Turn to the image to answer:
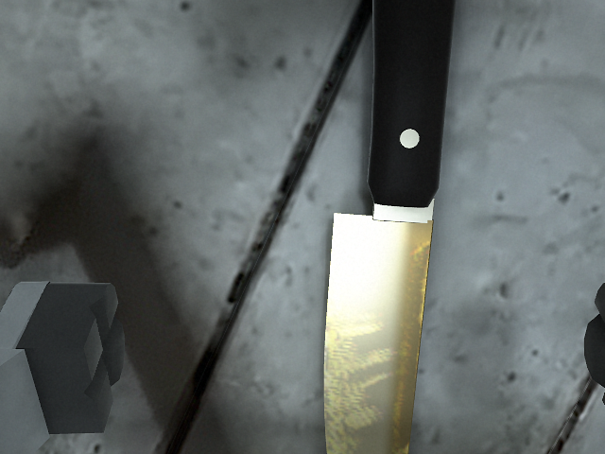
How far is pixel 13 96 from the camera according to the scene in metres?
0.155

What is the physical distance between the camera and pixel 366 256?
0.517 ft

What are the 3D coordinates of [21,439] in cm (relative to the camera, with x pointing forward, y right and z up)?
(10.1, -4.0, -3.1)

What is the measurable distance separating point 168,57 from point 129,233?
4.1 cm

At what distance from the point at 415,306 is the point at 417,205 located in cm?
2.4

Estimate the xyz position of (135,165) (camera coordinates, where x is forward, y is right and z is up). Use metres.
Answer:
(0.159, -0.038, 0.014)

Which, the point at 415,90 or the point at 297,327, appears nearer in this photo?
the point at 415,90

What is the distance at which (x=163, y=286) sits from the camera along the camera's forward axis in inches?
6.46

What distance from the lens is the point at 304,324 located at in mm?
166

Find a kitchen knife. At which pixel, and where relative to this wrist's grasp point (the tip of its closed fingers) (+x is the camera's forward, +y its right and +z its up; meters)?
[382,259], offset (0.040, 0.009, 0.006)

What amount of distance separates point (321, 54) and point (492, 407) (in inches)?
3.66

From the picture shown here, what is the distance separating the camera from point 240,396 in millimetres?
170

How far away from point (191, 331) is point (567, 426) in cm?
9.5

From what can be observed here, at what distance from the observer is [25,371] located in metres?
0.098

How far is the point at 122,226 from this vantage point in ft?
0.529

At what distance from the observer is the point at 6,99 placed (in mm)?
156

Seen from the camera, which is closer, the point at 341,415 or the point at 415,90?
the point at 415,90
